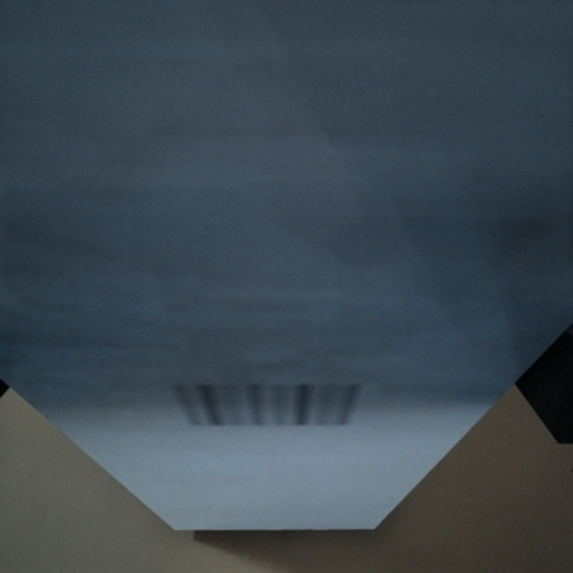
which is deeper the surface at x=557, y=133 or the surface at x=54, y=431 surface at x=54, y=431
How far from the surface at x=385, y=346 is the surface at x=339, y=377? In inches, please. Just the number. 0.3
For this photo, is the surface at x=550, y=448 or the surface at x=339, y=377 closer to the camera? surface at x=339, y=377
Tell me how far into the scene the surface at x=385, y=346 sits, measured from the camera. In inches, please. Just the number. 1.7
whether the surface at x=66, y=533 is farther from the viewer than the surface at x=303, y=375 yep
